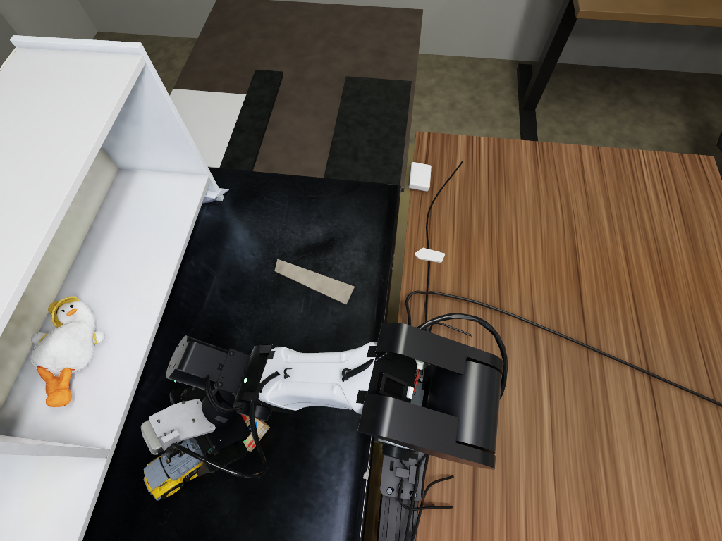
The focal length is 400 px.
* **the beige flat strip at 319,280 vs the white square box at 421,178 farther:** white square box
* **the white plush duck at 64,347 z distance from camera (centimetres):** 62.4
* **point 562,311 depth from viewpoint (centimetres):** 83.4
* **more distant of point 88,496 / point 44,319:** point 44,319
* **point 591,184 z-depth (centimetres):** 97.7
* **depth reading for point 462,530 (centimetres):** 66.8
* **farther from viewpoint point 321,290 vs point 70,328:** point 321,290
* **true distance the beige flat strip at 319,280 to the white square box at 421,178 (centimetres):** 36.3
